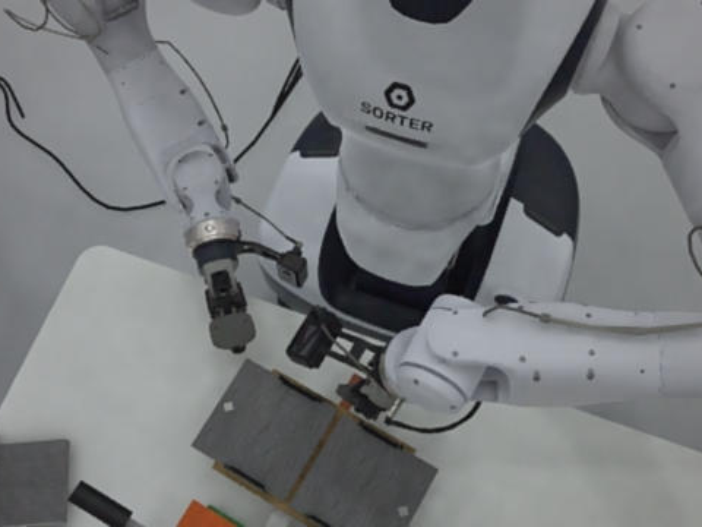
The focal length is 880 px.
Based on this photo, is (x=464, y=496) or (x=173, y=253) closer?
(x=464, y=496)

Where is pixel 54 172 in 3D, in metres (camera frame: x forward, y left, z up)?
(2.179, 0.735, 0.227)

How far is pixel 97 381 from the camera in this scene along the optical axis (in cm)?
125.9

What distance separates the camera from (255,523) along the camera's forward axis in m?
1.181

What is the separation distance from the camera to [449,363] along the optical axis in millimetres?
830

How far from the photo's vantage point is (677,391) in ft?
2.662

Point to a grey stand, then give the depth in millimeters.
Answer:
[31, 485], 1184 millimeters

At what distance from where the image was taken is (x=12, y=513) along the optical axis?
3.841 feet

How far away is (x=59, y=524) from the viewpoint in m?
1.184

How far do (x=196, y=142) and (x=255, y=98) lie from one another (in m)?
1.059

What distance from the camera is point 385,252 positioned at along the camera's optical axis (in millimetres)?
1241

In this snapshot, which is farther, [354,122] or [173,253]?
[173,253]

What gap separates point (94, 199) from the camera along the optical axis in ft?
6.999

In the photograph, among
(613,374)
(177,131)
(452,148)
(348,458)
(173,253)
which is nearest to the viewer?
(613,374)

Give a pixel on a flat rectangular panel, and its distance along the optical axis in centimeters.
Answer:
(357, 460), 113.1 centimeters

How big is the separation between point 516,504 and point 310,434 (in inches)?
11.66

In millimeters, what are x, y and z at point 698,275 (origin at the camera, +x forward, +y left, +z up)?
(2028, -796, -28)

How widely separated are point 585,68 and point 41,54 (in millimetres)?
1822

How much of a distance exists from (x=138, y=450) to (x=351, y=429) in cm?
30.9
